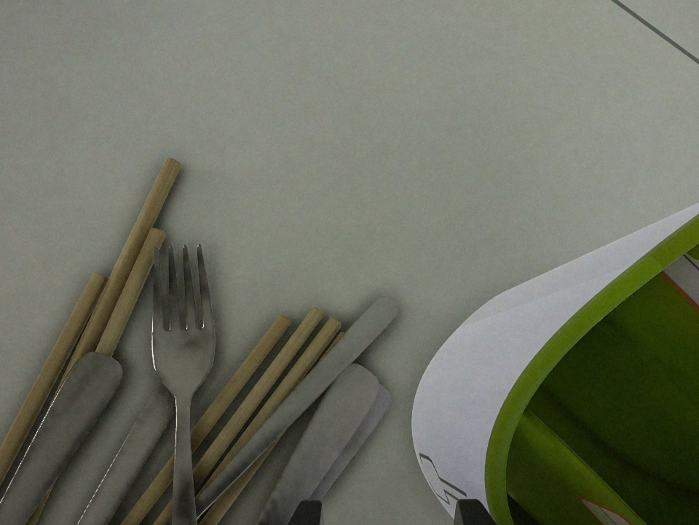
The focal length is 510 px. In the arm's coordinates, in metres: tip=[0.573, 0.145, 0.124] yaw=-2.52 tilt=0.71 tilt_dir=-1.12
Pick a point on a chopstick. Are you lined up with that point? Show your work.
Chopstick: pixel (143, 265)
Where the gripper would land, going straight down: (334, 445)
Gap right in the picture ~ -0.080 m
Gap up in the picture ~ 0.072 m
Picture right, in the arm's axes = (cos(yaw), sin(yaw)) = (cos(-2.52), sin(-2.52)) = (-0.813, -0.582)
Picture up, in the arm's axes = (-sin(yaw), cos(yaw)) = (0.582, -0.813)
Move = gap right * picture right + gap up * picture up = -0.080 * (-0.813, -0.582) + 0.072 * (0.582, -0.813) = (0.107, -0.012) m
Target = tip + move = (0.573, 0.145) + (0.107, -0.012) = (0.680, 0.133) m
Distance to move = sqrt(0.107**2 + (-0.012)**2) = 0.108 m
Lined up (within 0.02 m)? 0.108 >= 0.02, so no
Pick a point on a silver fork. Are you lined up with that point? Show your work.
Silver fork: pixel (171, 360)
Where the gripper would land, going straight down: (334, 445)
Gap right in the picture ~ -0.066 m
Gap up in the picture ~ 0.034 m
Picture right, in the arm's axes = (cos(yaw), sin(yaw)) = (cos(-2.52), sin(-2.52)) = (-0.813, -0.582)
Picture up, in the arm's axes = (-sin(yaw), cos(yaw)) = (0.582, -0.813)
Move = gap right * picture right + gap up * picture up = -0.066 * (-0.813, -0.582) + 0.034 * (0.582, -0.813) = (0.073, 0.011) m
Target = tip + move = (0.573, 0.145) + (0.073, 0.011) = (0.646, 0.156) m
Distance to move = sqrt(0.073**2 + 0.011**2) = 0.074 m
Lined up (within 0.02 m)? 0.074 >= 0.02, so no
